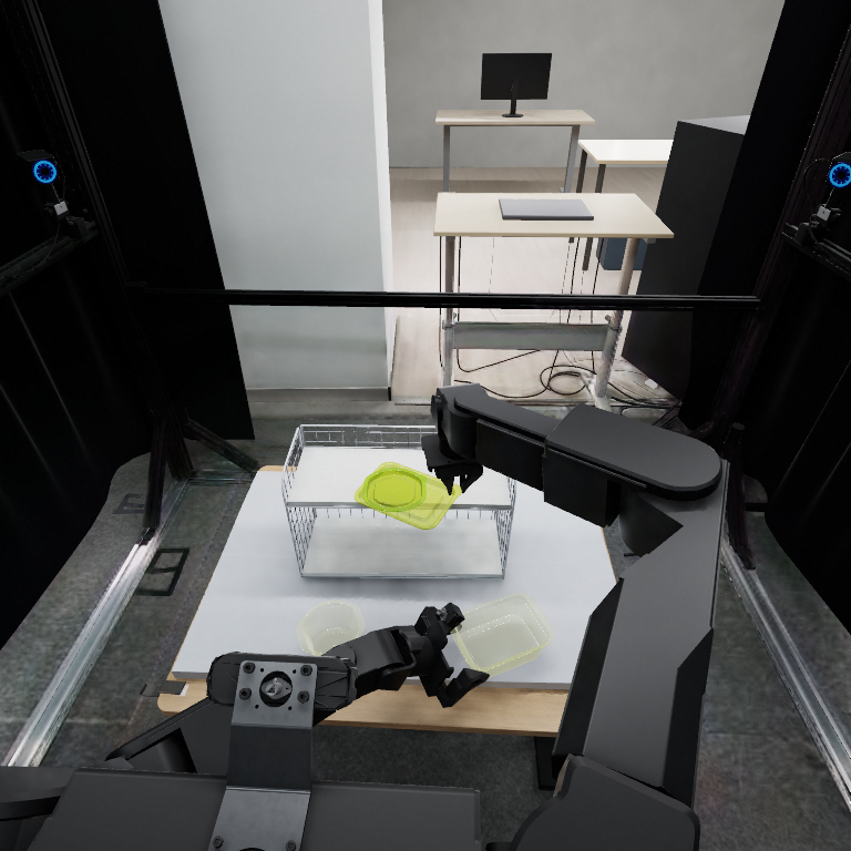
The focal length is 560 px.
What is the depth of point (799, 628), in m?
1.699
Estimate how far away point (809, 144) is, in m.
1.466
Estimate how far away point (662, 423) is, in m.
2.543
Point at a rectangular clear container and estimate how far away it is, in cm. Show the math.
Position in the image: (518, 637)
Opposite edges: (459, 652), (544, 615)
Span in the image = √((544 − 459)² + (652 − 615)²) = 93 px
Actual span ≈ 16.1 cm
Depth = focal length × actual span / span in the image = 560 × 16.1 / 93 = 96.9 cm
